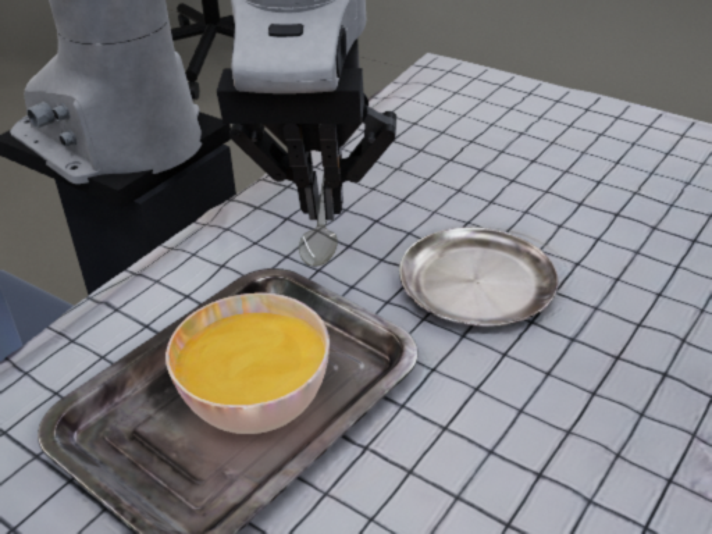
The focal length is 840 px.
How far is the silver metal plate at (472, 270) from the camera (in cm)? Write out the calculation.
Physical size ≈ 13.9 cm
Edges: (399, 267), (557, 285)
Size in the image = √((557 - 399)² + (285 - 267)²) = 159 px
Distance = focal length · physical size / size in the image = 840 · 13.9 / 159 = 73.4 cm
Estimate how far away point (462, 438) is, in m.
0.604
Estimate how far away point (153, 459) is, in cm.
59.6
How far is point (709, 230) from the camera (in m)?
0.799
